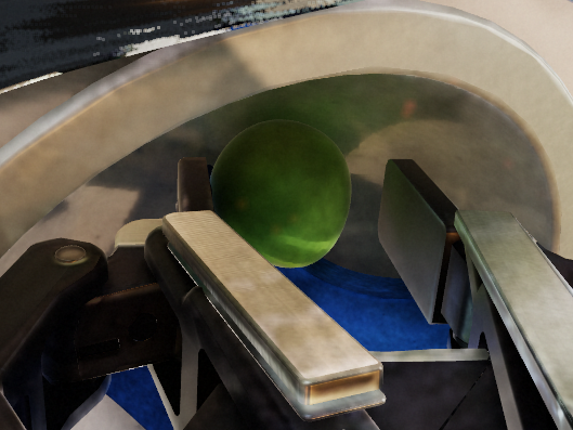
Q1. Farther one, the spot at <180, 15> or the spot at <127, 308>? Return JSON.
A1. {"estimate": "spot at <127, 308>"}

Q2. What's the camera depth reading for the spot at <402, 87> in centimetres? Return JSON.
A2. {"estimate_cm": 16.0}

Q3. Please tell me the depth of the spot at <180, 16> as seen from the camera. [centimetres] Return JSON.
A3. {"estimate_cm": 8.8}

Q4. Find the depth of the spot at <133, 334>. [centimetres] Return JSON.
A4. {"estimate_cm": 12.3}

